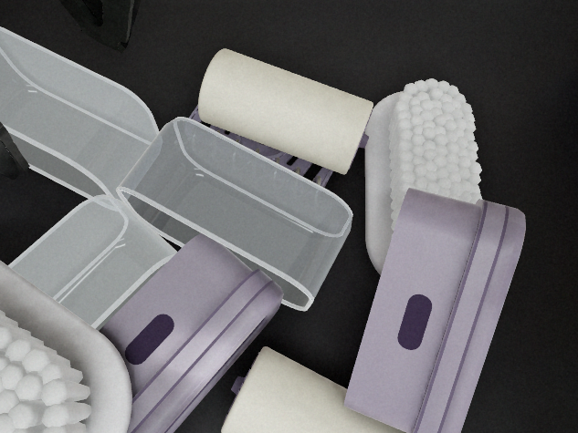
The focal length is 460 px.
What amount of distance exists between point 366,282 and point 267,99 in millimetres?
79

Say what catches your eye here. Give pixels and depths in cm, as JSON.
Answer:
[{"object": "purple end cap", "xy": [435, 253], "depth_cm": 12.3}, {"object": "cream lint roller", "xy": [278, 97], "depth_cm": 16.6}]

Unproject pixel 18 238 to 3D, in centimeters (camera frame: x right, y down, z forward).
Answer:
(-10.4, 0.8, 17.7)

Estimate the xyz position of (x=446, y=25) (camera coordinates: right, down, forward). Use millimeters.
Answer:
(78, -94, 226)

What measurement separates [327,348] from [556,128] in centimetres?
14.6

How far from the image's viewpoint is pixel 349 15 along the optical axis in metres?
0.224

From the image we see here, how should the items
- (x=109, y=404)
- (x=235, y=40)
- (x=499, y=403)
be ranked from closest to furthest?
(x=109, y=404), (x=499, y=403), (x=235, y=40)

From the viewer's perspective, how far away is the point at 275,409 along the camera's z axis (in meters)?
0.134

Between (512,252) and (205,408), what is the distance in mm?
113

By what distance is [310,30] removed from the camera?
8.64 inches

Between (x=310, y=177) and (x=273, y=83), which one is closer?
(x=273, y=83)

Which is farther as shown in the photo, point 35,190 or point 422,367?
point 35,190

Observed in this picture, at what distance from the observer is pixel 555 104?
8.42 inches

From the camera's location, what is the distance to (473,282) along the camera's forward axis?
0.119 metres

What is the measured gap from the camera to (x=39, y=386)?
0.099 metres

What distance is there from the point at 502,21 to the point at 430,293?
172mm

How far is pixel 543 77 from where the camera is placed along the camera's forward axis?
21.9cm

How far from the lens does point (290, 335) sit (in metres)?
0.171
